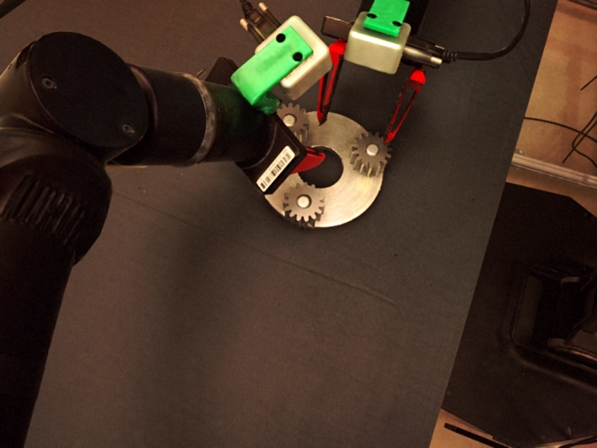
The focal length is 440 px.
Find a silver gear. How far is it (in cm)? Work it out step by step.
Position in the image: (289, 208)
Opposite edges: (282, 205), (324, 205)
Size in pixels = 324 - 282 = 42 px
True size: about 4.2 cm
Distance = focal length * true size / size in pixels = 440 * 4.2 / 42 = 44.0 cm
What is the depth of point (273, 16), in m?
0.33
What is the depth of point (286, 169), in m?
0.34
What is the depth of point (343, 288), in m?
0.45
